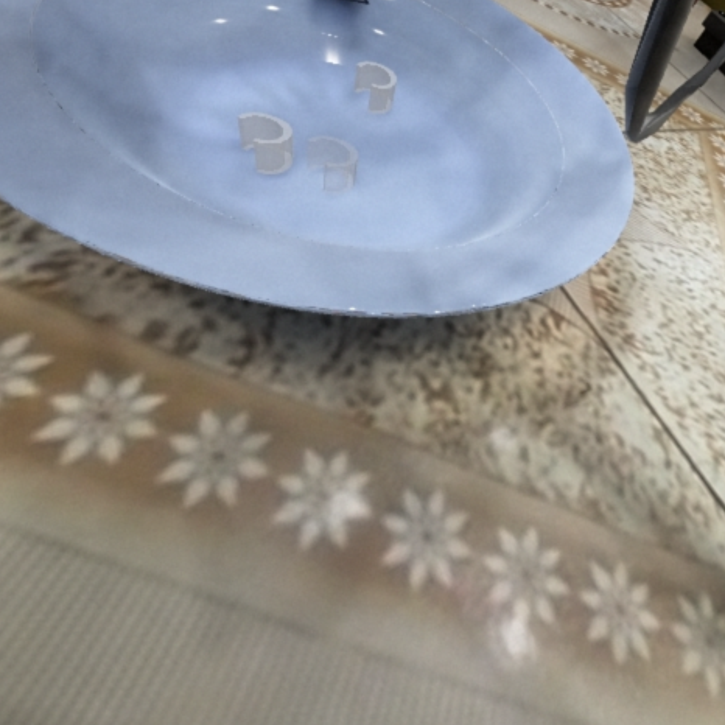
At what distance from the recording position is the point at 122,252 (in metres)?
0.07

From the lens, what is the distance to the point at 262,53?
0.531 ft

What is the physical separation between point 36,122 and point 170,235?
4.0 centimetres

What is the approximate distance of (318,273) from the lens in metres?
0.08

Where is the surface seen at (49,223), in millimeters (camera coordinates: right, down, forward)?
(-49, -23, 73)

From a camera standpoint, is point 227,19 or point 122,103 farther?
point 227,19

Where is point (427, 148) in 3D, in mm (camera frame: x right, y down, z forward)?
(32, -90, 155)

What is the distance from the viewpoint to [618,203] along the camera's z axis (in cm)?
10.1

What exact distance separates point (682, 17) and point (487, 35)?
0.14 meters

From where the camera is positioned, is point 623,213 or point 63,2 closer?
point 623,213

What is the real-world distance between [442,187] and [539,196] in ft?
0.14

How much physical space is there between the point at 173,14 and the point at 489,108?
4.68 inches

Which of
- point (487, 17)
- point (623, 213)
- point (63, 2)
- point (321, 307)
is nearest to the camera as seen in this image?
point (321, 307)

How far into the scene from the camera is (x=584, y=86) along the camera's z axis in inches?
5.40

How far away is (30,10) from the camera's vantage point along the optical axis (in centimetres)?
11.2

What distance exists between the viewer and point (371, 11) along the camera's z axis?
16.6cm

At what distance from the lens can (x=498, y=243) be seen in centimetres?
9.1

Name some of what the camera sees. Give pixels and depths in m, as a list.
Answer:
- plate (58,94): 0.101 m
- small white plastic clip (273,154): 0.127 m
